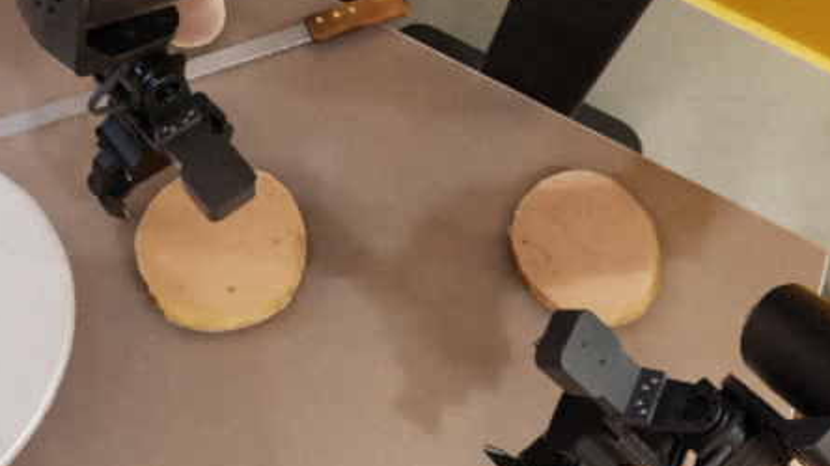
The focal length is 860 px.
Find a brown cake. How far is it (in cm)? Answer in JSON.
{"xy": [566, 250], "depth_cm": 89.4}
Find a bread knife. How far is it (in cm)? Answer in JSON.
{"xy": [362, 17], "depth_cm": 99.0}
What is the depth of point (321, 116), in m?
0.940
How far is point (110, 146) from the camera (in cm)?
74.8
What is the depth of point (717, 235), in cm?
96.1
